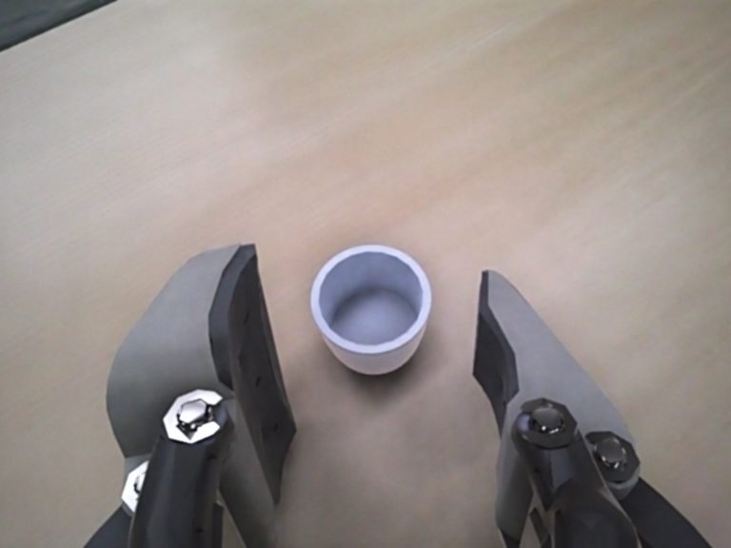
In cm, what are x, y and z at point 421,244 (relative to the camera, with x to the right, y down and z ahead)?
(1.7, -0.9, 16.8)

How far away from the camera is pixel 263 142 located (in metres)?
0.191

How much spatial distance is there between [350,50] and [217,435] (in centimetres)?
17.1

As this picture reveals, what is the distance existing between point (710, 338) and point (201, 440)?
0.446 ft

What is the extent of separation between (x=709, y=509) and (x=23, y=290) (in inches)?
7.64

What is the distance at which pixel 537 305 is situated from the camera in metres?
0.157

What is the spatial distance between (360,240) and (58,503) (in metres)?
0.106

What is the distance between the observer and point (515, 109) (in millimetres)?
192

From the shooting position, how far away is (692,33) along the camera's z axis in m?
0.205

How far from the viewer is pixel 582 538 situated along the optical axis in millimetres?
65

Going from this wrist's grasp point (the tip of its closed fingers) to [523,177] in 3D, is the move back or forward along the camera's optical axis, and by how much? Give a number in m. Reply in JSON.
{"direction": "forward", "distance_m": 0.044}

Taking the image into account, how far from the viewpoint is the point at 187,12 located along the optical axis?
0.227m

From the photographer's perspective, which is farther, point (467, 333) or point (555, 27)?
point (555, 27)

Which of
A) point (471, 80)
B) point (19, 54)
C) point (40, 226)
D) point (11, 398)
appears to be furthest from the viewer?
point (19, 54)

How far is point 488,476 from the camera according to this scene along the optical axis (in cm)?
13.6

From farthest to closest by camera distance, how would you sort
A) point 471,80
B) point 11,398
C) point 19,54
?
point 19,54
point 471,80
point 11,398

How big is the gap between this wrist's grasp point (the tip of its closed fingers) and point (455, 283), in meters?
0.036

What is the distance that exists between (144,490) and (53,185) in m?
0.150

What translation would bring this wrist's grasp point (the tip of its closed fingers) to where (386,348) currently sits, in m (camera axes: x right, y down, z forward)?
(0.002, 0.015, -0.006)

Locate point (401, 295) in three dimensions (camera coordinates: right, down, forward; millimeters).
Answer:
(10, 6, 155)

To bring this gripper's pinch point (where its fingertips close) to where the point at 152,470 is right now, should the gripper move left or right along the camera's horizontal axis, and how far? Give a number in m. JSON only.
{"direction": "left", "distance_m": 0.031}

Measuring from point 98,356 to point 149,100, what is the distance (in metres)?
0.099

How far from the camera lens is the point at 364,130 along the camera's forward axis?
0.191 meters

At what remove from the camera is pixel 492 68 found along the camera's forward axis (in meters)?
0.202

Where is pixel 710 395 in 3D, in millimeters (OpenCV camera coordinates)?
(88, 31, 142)

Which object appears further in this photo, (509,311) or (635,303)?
(635,303)

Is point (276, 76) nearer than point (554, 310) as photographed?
No
